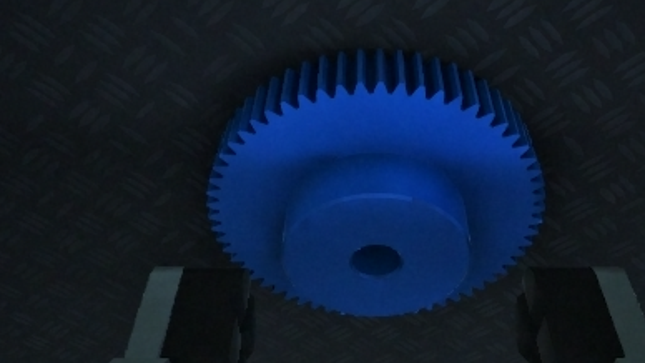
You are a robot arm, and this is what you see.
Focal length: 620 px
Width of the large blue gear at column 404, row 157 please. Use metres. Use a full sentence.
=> A gripper closing on the large blue gear at column 404, row 157 needs an opening of about 0.059 m.
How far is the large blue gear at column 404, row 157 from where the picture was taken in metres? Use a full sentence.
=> Along the camera's viewing axis, the large blue gear at column 404, row 157 is 0.107 m out.
